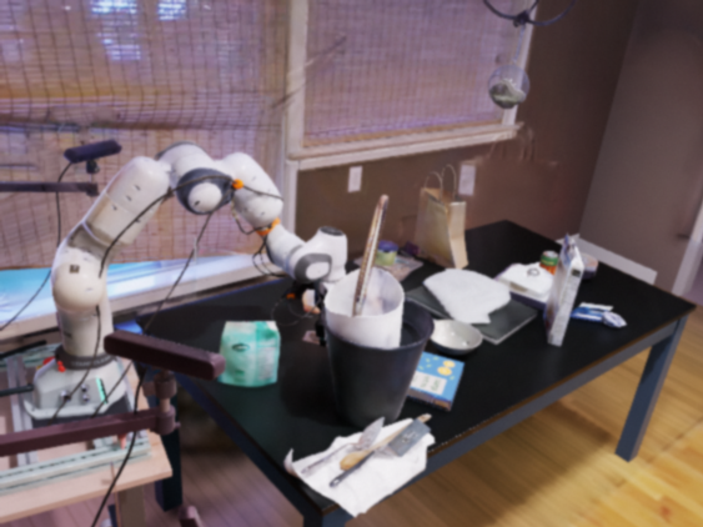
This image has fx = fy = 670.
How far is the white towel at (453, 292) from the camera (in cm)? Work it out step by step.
Physical size: about 29.6 cm
Edges: (423, 282), (501, 308)
Size in pixels = sqrt((501 - 423)^2 + (308 - 282)^2) = 82 px
Depth = focal length * physical size / size in pixels = 670 * 29.6 / 82 = 241.9 cm
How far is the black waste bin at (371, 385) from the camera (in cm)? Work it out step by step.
Physical size: about 22.1 cm
Edges: (331, 370), (420, 358)
Size in pixels = sqrt((420 - 331)^2 + (370 - 358)^2) = 90 px
Depth = focal length * physical size / size in pixels = 670 * 22.1 / 90 = 164.5 cm
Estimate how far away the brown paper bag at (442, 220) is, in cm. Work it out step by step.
Physical size: about 18.5 cm
Edges: (417, 222), (464, 220)
Size in pixels = sqrt((464 - 417)^2 + (222 - 220)^2) = 47 px
Depth = focal length * physical size / size in pixels = 670 * 18.5 / 47 = 263.7 cm
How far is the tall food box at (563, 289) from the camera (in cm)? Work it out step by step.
Physical size: about 32.7 cm
Edges: (549, 343), (576, 244)
Size in pixels = sqrt((576 - 549)^2 + (343 - 244)^2) = 103 px
Depth = focal length * physical size / size in pixels = 670 * 32.7 / 103 = 212.7 cm
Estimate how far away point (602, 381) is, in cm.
338.0
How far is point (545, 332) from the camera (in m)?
2.213
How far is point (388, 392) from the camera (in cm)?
160.9
